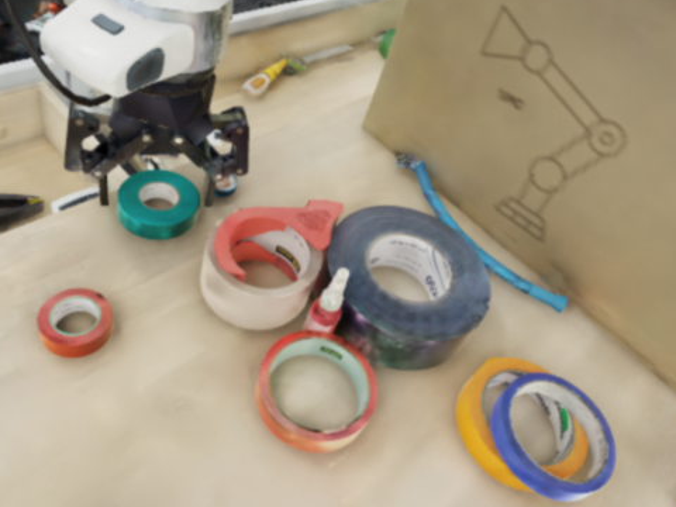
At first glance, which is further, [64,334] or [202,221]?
[202,221]

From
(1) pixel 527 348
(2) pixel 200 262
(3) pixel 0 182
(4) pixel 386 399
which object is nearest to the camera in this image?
(4) pixel 386 399

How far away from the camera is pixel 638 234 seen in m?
0.531

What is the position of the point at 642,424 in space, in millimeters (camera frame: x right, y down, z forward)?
(274, 153, 539)

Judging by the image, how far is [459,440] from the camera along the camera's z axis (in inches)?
18.96

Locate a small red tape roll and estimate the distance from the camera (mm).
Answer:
[62, 347], 427 mm

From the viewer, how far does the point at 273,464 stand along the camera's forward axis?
0.430 meters

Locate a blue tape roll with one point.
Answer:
(569, 400)

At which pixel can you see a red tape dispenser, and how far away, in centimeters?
(247,220), 49.5 centimeters

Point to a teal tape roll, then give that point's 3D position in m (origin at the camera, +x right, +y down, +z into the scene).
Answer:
(176, 183), at (-0.154, -0.067, 0.552)

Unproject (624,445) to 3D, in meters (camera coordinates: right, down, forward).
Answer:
(0.248, 0.166, 0.519)

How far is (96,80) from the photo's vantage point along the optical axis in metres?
0.350

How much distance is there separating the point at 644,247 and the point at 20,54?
797 millimetres

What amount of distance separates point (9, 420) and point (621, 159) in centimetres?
52.3

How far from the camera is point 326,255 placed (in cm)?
51.1

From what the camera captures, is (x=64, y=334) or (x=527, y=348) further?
(x=527, y=348)

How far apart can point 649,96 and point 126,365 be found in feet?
1.532

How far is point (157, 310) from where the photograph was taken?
1.591 feet

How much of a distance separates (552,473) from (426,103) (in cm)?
38.2

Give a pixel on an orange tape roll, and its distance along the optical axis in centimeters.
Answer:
(499,373), 50.2 centimeters

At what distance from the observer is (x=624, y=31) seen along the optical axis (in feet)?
1.528

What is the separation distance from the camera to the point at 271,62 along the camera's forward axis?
101.8 cm
